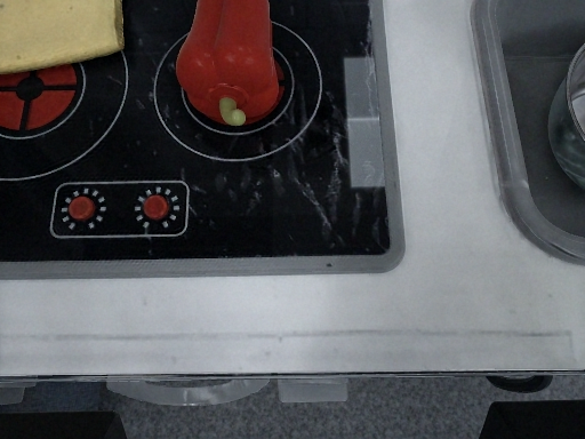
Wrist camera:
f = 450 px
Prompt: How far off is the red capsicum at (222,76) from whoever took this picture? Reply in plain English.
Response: Approximately 203 millimetres.

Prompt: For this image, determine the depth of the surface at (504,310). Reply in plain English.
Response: Somewhere near 209 millimetres.

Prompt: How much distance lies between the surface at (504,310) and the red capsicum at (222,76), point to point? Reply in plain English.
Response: Best guess: 168 millimetres.

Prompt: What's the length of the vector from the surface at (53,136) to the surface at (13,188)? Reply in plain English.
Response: I'd say 33 millimetres.

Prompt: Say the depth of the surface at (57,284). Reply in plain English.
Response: Maybe 217 millimetres.

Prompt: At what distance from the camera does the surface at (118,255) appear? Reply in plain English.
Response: The depth is 217 millimetres.

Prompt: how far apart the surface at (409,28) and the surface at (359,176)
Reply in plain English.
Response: They're about 100 millimetres apart.

